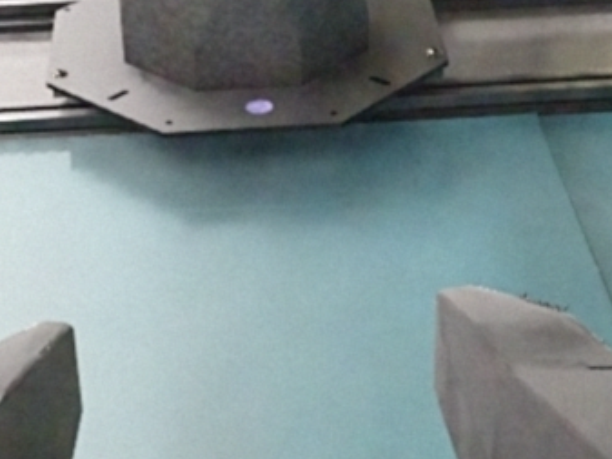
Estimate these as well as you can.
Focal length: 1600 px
1. Which of point <213, 58> and point <320, 369> is at the greater distance from the camera? Tell me briefly.
Looks like point <213, 58>.
2. Which is closest to the camera between point <8, 318> and point <44, 363>? Tell me briefly.
Point <44, 363>.
3. From this vantage point, how far off is point <2, 193>? Tell me briefly.
I'd say 78.2 cm.
4. Depth to point <253, 4>, please. Tell me briefly.
Point <253, 4> sits about 76.5 cm away.
5. Point <93, 352>: more than 30 cm from the lens or not? Reply YES or NO.
YES.
